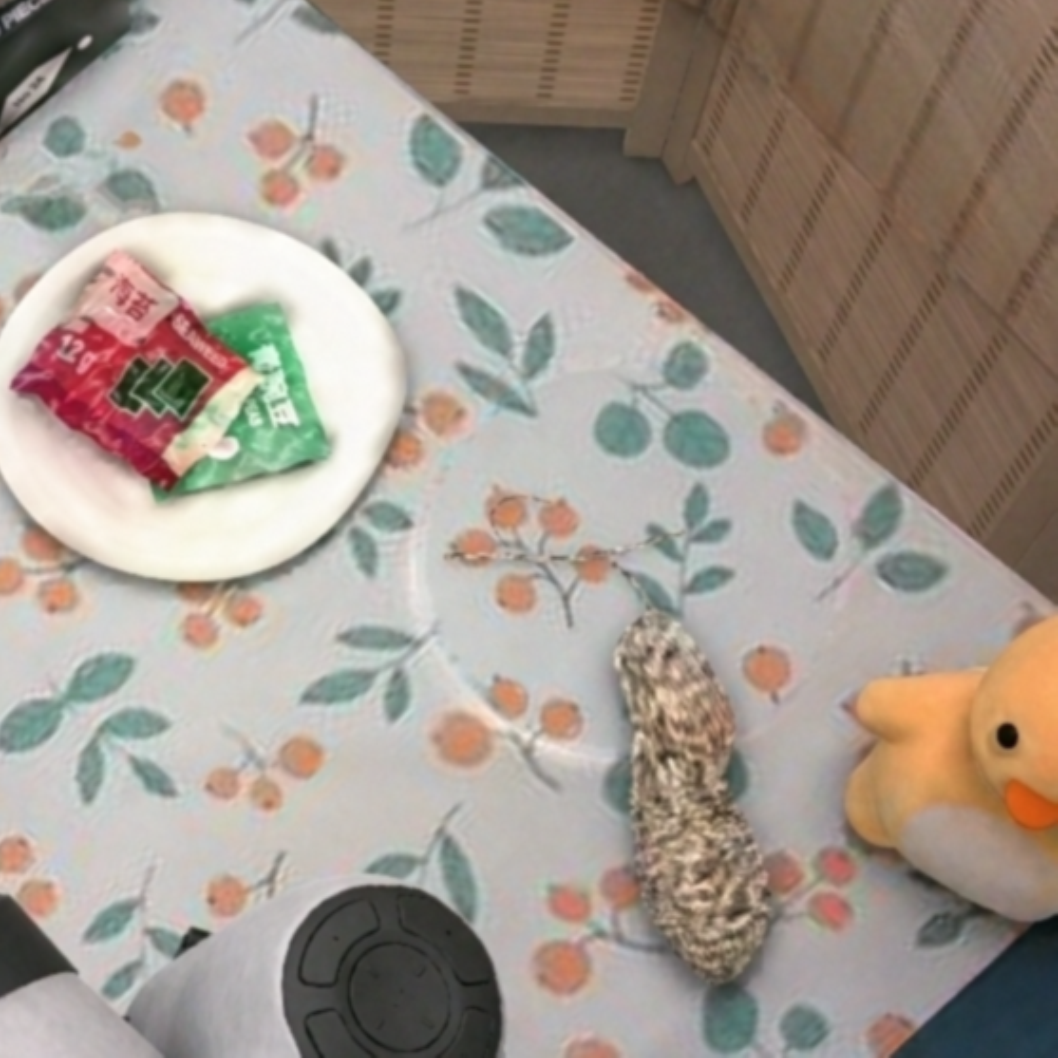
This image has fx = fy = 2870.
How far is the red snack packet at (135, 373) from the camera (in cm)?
152.8
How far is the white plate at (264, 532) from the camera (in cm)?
152.8
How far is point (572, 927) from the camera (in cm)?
141.1
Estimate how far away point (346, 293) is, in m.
1.52
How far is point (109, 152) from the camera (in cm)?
156.0
